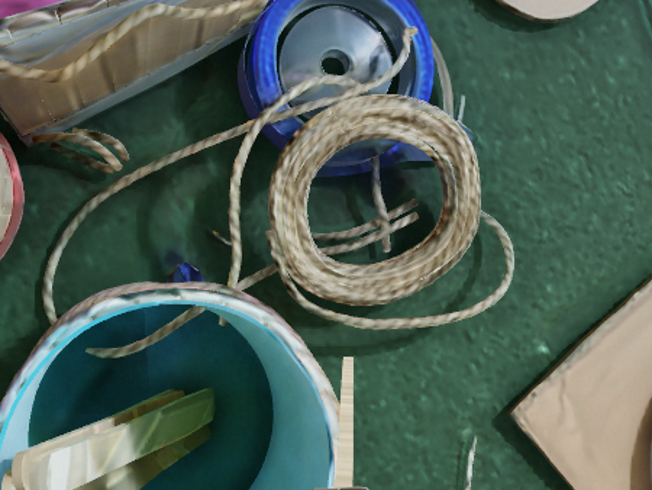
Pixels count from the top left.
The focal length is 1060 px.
- Estimate the camera's range to the loose craft stick seen at (348,441). Measure in cm.
- Around 14.4 cm.
- From where this photo was taken, how far away is the wooden stick box seen at (174,13)? Measure in cm.
- About 24.8 cm.
- depth of the brown cardboard square seen at (649,345)
Measure in cm.
- 36.7 cm or so.
- Which is closer to the camera if you compare the brown twine coil seen at (293,234) and point (76,470)?
- It looks like point (76,470) is nearer.
- Depth check: which is nearer the camera, point (284,202) or point (60,55)?
- Point (60,55) is the nearer one.
